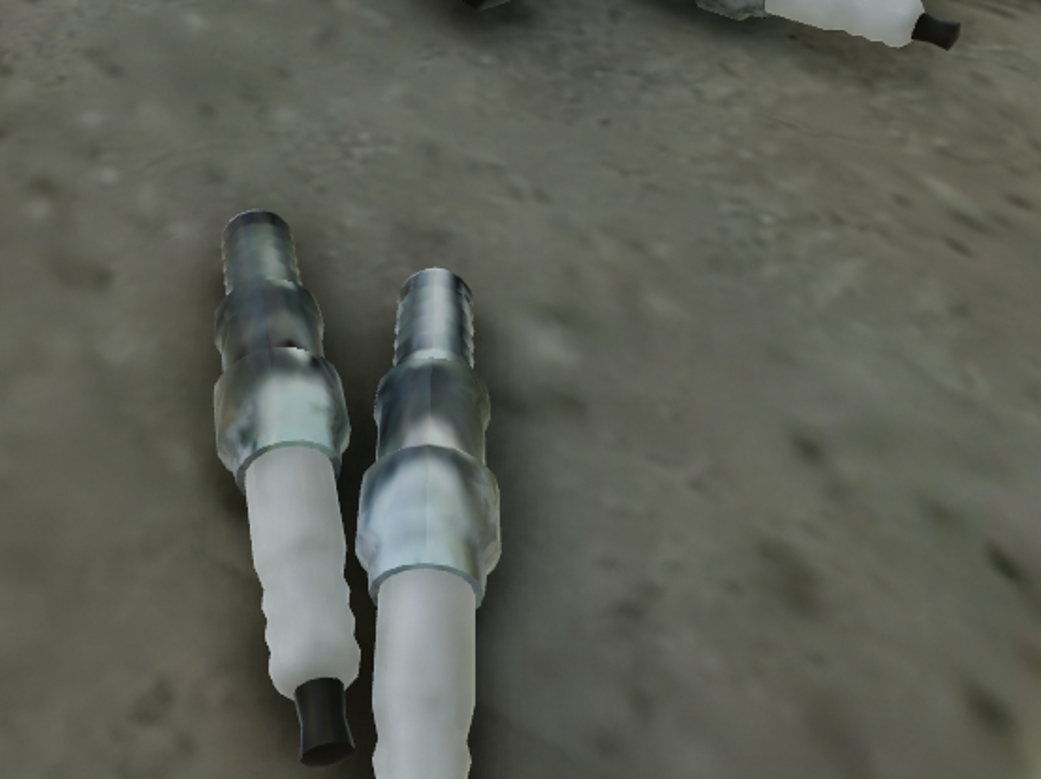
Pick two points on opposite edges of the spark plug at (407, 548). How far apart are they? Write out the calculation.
Actual size ≈ 1.7 cm
Opposite edges: (355, 548), (499, 548)
Size in the image = 499 - 355 = 144 px
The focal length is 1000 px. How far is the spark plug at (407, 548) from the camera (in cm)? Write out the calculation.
Distance = focal length * actual size / size in the image = 1000 * 1.7 / 144 = 11.8 cm
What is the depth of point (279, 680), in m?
0.105
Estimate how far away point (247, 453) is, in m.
0.122
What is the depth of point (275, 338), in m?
0.133
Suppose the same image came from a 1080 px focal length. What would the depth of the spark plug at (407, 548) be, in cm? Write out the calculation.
Distance = focal length * actual size / size in the image = 1080 * 1.7 / 144 = 12.8 cm
